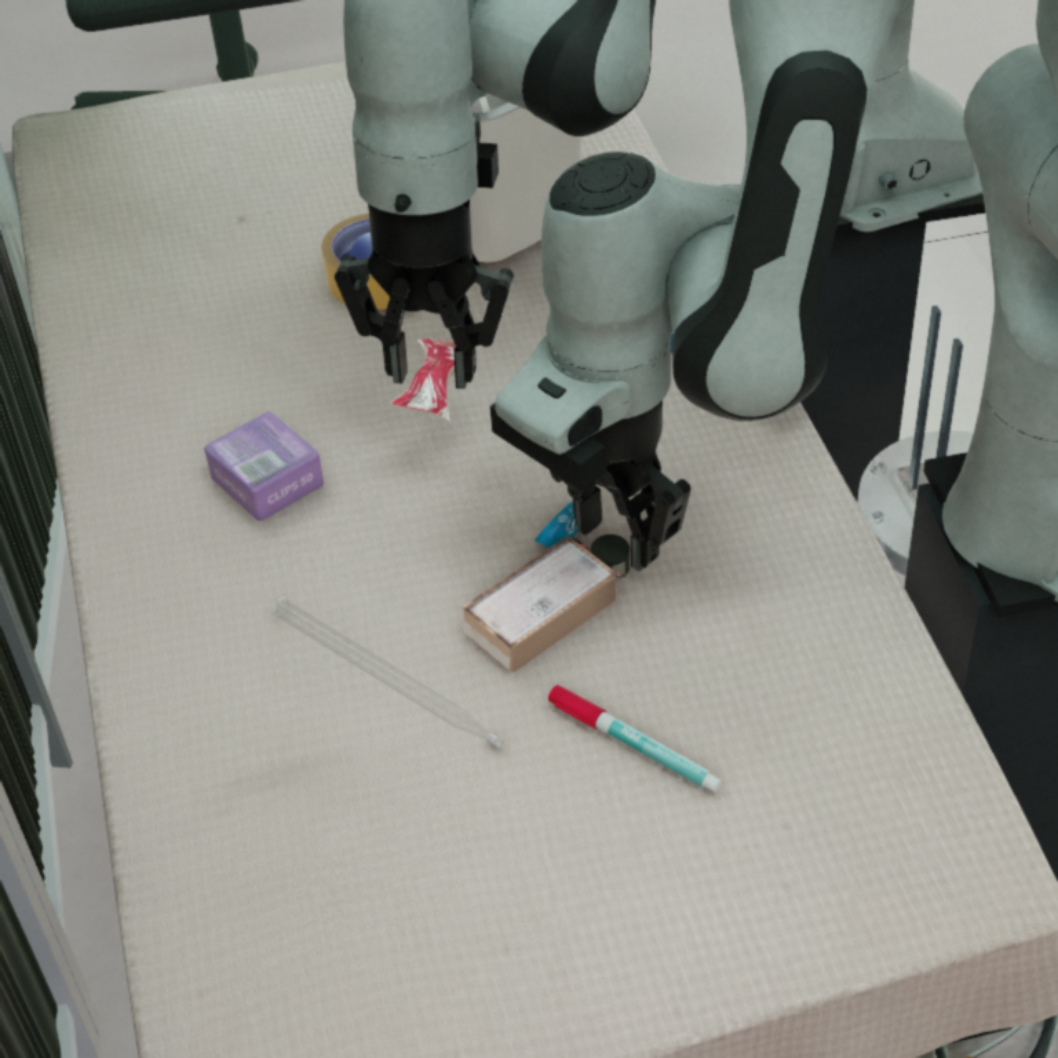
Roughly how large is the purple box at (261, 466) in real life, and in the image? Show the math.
Physical size ≈ 7.7 cm
Edges: (223, 488), (305, 441)
Size in pixels = √((305 - 223)² + (488 - 441)²) = 95 px
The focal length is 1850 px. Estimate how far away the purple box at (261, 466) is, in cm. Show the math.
Depth = focal length × physical size / size in pixels = 1850 × 7.7 / 95 = 149.9 cm
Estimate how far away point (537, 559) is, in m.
1.430
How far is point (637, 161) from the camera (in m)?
1.216
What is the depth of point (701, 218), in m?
1.224
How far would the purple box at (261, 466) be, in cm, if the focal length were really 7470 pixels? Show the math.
Depth = focal length × physical size / size in pixels = 7470 × 7.7 / 95 = 605.5 cm
